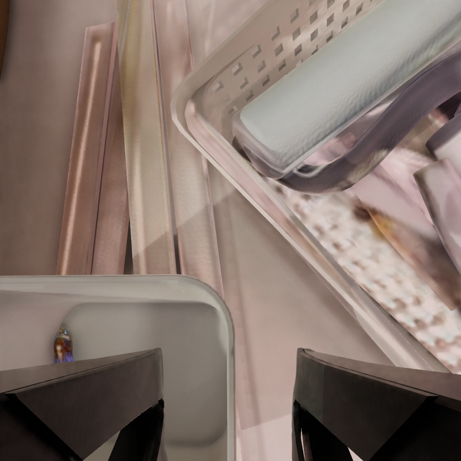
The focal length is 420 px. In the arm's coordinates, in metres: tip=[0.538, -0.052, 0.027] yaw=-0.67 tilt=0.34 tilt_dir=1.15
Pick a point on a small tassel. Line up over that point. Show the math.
Small tassel: pixel (65, 348)
Going straight down, the gripper lands at: (232, 367)
Offset right in the image ≈ -0.077 m
Offset up in the image ≈ -0.002 m
Image right, in the arm's axes = (cos(yaw), sin(yaw)) = (cos(-0.67), sin(-0.67)) = (0.784, -0.621)
Image up, in the arm's axes = (-sin(yaw), cos(yaw)) = (0.621, 0.784)
Move = offset right * image right + offset up * image up = -0.077 * (0.784, -0.621) + (-0.002) * (0.621, 0.784) = (-0.062, 0.046) m
New position = tip + move = (0.538, -0.052) + (-0.062, 0.046) = (0.476, -0.006) m
Distance to move = sqrt((-0.062)^2 + 0.046^2) = 0.077 m
Lined up before moving (within 0.02 m)? 0.077 >= 0.02, so no
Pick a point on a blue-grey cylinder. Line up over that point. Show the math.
Blue-grey cylinder: pixel (358, 69)
Going straight down, the gripper lands at: (232, 367)
Offset right in the image ≈ 0.045 m
Offset up in the image ≈ 0.104 m
Image right, in the arm's axes = (cos(yaw), sin(yaw)) = (cos(-0.67), sin(-0.67)) = (0.784, -0.621)
Image up, in the arm's axes = (-sin(yaw), cos(yaw)) = (0.621, 0.784)
Move = offset right * image right + offset up * image up = 0.045 * (0.784, -0.621) + 0.104 * (0.621, 0.784) = (0.100, 0.054) m
New position = tip + move = (0.538, -0.052) + (0.100, 0.054) = (0.638, 0.002) m
Distance to move = sqrt(0.100^2 + 0.054^2) = 0.114 m
Lined up before moving (within 0.02 m)? 0.114 >= 0.02, so no
